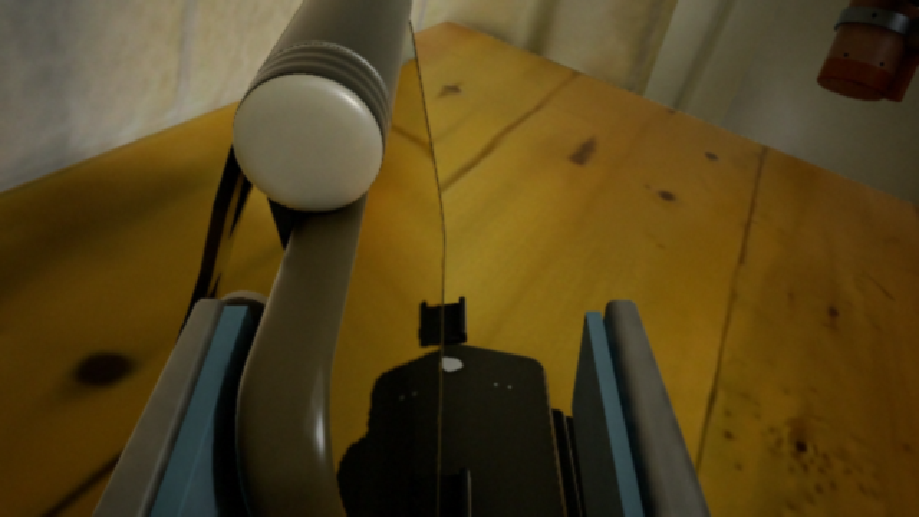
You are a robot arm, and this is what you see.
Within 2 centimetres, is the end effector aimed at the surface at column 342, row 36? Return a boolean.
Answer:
false
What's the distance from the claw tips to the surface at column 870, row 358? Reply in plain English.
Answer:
About 30.6 centimetres.
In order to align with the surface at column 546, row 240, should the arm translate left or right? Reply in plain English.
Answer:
right
